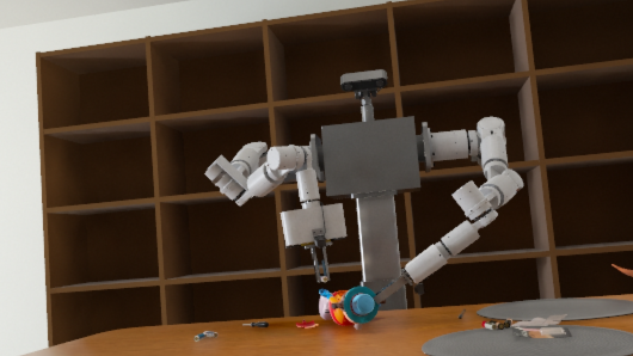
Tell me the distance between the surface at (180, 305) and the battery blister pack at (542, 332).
Approximately 2.22 m.
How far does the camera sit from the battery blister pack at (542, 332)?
Depth: 1.16 m.
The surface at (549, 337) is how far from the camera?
About 1.14 m from the camera.
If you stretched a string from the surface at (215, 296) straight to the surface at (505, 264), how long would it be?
That's roughly 1.51 m.
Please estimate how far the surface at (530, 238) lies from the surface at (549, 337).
The distance is about 1.90 m.
